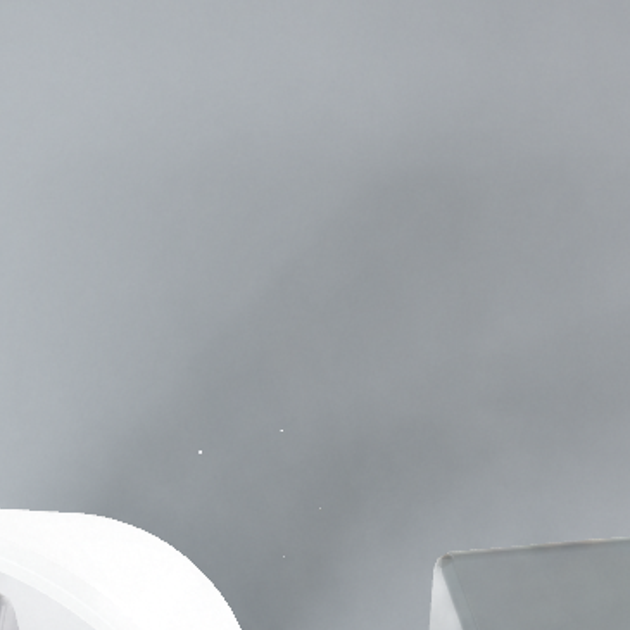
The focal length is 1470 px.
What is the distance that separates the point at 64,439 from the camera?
0.329 meters

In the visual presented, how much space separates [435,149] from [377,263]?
2.9 centimetres

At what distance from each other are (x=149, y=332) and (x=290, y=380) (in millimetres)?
34

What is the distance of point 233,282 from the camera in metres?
0.332

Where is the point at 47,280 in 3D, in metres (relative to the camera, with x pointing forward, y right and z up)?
(0.332, -0.061, 0.008)

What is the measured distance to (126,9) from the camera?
0.339 metres

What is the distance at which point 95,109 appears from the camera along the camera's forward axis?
1.104ft

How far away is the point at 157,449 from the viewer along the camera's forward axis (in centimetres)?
32.9

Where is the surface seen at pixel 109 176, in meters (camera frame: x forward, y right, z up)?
(0.335, -0.047, 0.032)

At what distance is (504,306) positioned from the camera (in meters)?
0.332

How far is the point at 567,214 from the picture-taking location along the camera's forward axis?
1.095 feet

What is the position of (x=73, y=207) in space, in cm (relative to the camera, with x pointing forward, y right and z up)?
(33.4, -5.5, 2.5)

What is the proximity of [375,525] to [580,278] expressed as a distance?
71 millimetres

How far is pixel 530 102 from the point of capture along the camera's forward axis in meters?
0.336

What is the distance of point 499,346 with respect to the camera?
0.331 metres
